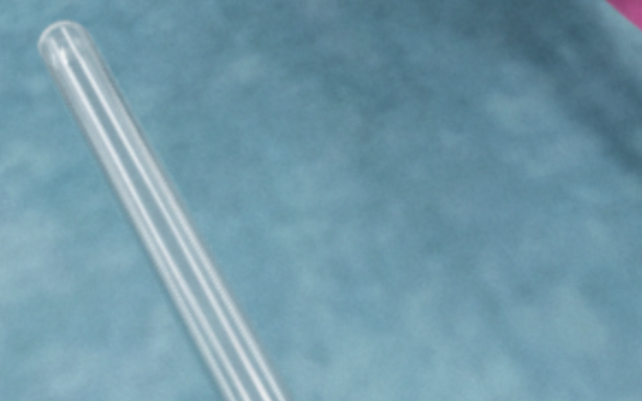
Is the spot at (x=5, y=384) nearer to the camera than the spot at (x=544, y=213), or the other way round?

The spot at (x=5, y=384), by the look of it.

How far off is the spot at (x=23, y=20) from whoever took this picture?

Close to 31.5cm.

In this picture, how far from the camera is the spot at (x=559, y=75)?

Around 31.8cm.

